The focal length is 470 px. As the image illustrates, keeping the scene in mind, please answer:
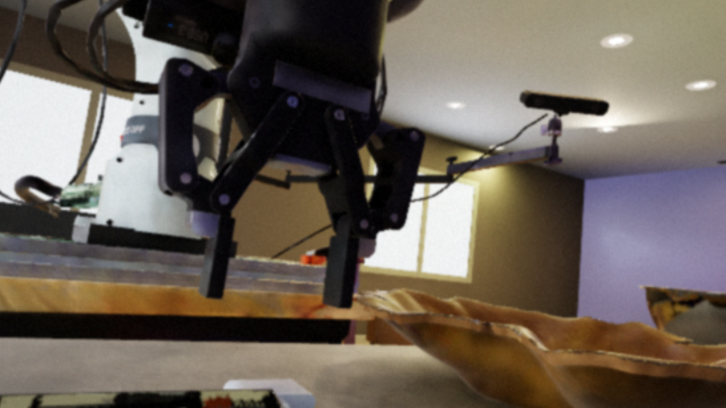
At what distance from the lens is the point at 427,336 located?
0.267 m

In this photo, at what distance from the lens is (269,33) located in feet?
0.709

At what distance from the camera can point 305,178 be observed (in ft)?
4.797

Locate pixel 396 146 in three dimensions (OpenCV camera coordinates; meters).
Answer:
(0.018, -0.031, 0.256)

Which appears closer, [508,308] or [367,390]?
[367,390]

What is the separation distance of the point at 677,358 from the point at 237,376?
29.2 centimetres

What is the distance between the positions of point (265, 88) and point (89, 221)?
42.3 centimetres

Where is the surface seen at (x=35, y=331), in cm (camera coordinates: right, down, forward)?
(-32.1, 12.5, 44.6)

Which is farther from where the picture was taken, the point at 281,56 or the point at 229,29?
the point at 229,29

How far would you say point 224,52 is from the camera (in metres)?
0.298

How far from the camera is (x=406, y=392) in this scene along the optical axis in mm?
277

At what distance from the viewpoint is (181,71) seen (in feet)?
0.660

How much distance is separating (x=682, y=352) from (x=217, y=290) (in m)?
0.314

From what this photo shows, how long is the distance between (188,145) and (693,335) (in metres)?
0.533

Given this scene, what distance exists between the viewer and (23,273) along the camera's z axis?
1.466 feet

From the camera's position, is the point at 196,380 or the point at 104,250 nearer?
the point at 196,380

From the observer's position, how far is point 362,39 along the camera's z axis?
0.731ft
